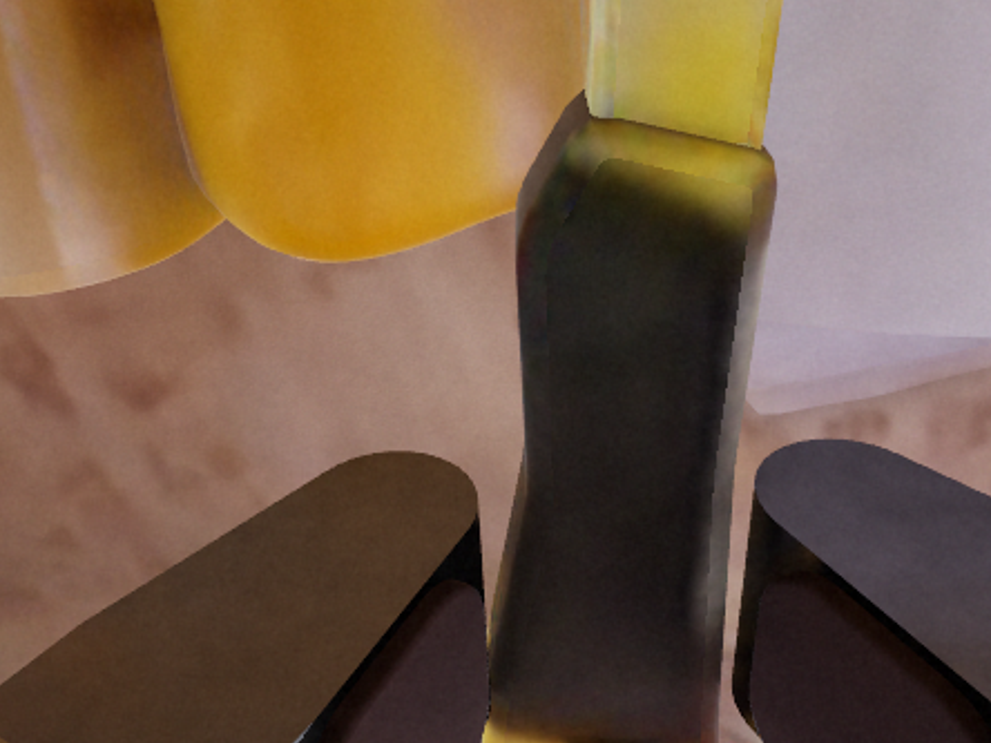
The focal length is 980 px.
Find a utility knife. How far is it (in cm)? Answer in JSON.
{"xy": [675, 175], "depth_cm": 9.2}
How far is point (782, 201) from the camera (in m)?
0.22
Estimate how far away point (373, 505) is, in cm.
11.0
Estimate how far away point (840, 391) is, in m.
0.34
